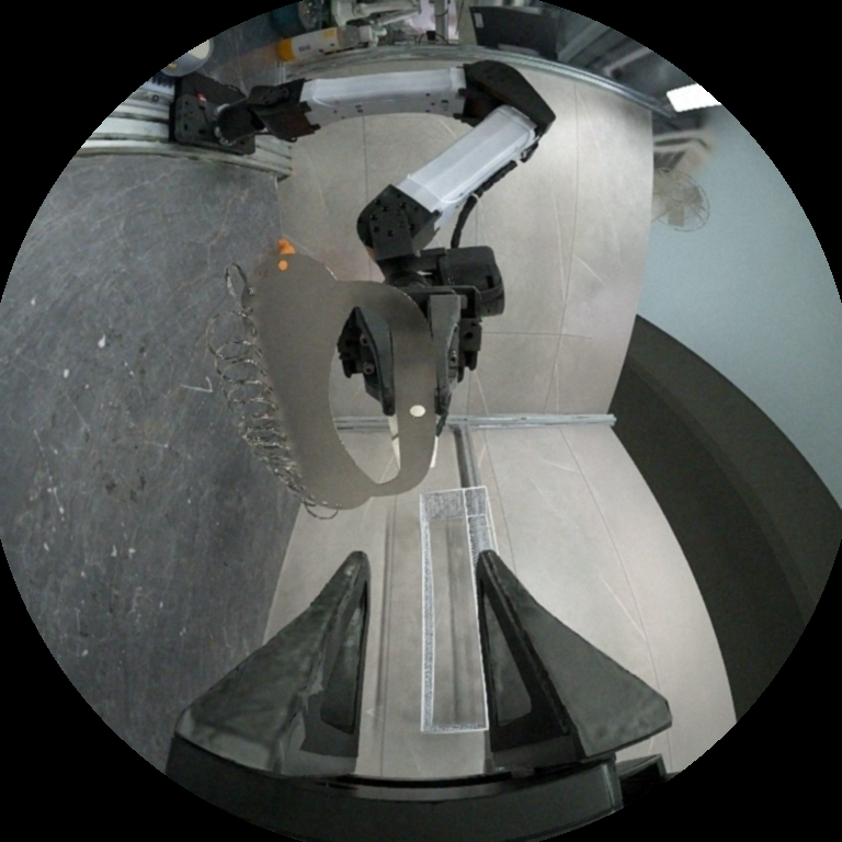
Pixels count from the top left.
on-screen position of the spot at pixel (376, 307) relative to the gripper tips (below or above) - Above
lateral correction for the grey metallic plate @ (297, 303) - Left
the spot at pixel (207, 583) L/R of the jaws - Left
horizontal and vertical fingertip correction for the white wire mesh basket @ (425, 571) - Right: 0.4 inches / down: 13.8 inches
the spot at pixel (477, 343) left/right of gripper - Right
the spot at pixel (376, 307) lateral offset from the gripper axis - Left: 0.7 inches
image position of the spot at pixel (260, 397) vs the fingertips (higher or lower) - Higher
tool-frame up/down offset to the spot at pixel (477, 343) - Up: 1.8 inches
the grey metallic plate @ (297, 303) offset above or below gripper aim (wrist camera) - Up: 3.2 inches
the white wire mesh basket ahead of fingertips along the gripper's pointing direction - 9.8 inches
